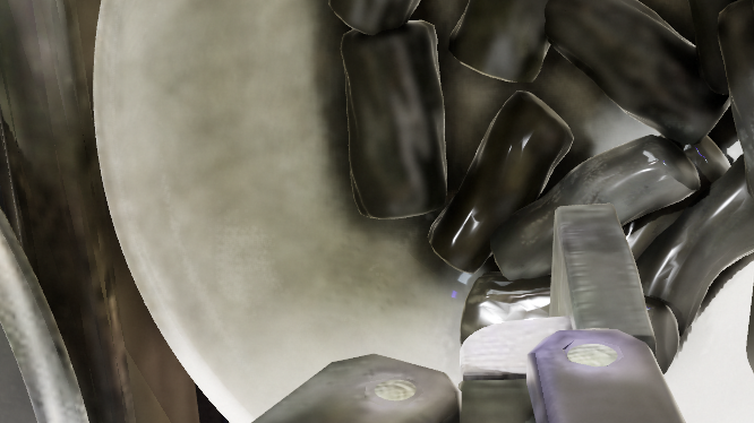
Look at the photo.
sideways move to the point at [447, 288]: left by 25 mm
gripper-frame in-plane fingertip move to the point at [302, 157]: left by 57 mm; down by 37 mm
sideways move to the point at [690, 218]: right by 25 mm
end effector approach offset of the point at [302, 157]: 137 mm
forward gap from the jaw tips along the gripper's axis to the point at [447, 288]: 135 mm
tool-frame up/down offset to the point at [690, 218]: down by 41 mm
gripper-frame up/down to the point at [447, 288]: down by 68 mm
